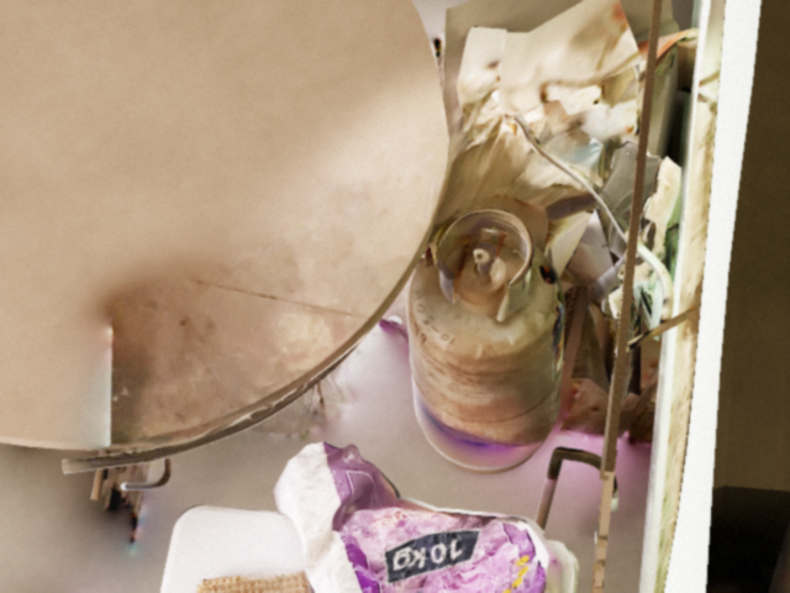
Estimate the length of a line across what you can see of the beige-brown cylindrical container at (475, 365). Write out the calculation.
True size ≈ 30.7 cm
Edges: (408, 340), (564, 340)
Size in pixels = 564 − 408 = 156 px
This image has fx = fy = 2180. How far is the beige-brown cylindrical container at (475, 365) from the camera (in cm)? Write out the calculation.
Depth = focal length × true size / size in pixels = 2180 × 30.7 / 156 = 429.0 cm
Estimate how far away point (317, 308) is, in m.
4.02
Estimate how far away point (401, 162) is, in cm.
416.1
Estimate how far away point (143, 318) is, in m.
4.02
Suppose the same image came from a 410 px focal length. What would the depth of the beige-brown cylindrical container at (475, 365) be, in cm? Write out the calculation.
Depth = focal length × true size / size in pixels = 410 × 30.7 / 156 = 80.7 cm
